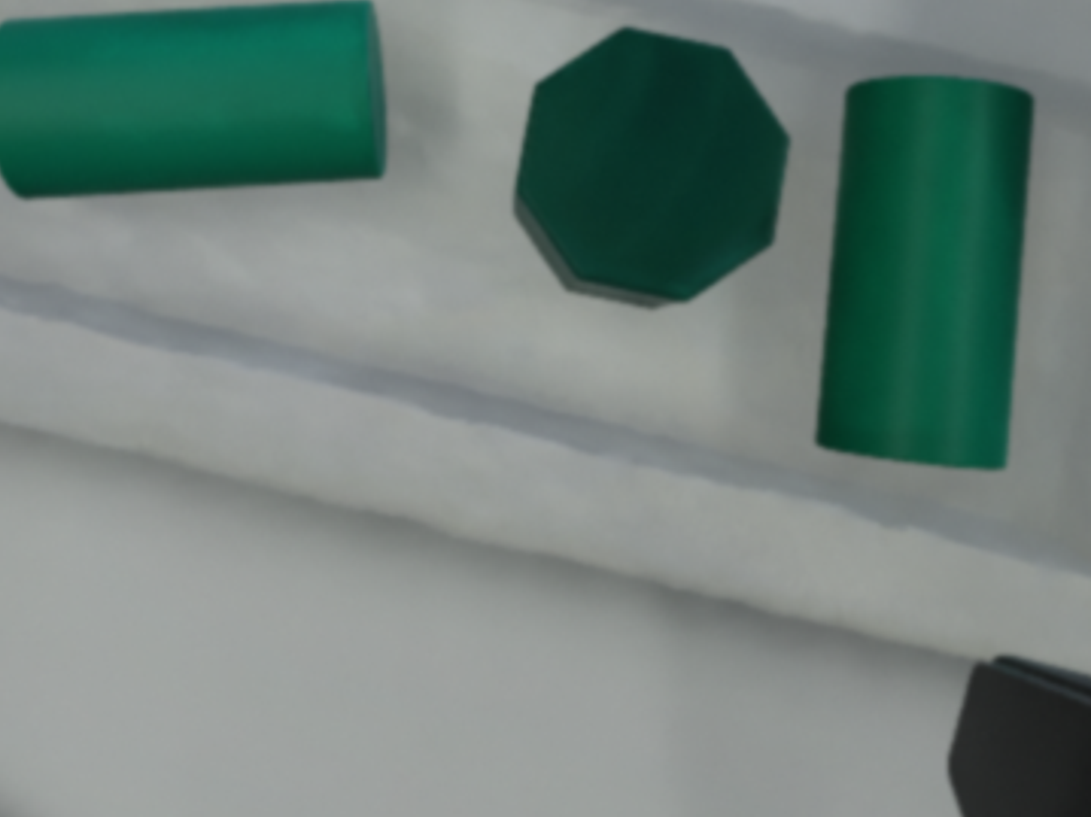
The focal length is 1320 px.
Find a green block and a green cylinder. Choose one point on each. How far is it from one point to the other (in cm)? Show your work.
Green block: at (654, 217), depth: about 18.9 cm
Green cylinder: at (241, 126), depth: about 20.3 cm
Difference across the image: about 6.3 cm
Depth difference = 20.3 - 18.9 = 1.4 cm
Straight-line distance = sqrt(difference across the image^2 + depth difference^2) = sqrt(6.3^2 + 1.4^2) = 6.5 cm
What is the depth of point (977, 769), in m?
0.089
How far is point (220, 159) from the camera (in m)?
0.206
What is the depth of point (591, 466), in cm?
21.1
